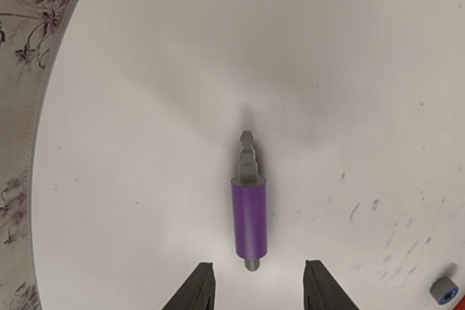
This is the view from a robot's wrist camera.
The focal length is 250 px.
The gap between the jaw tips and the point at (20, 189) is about eleven inches.
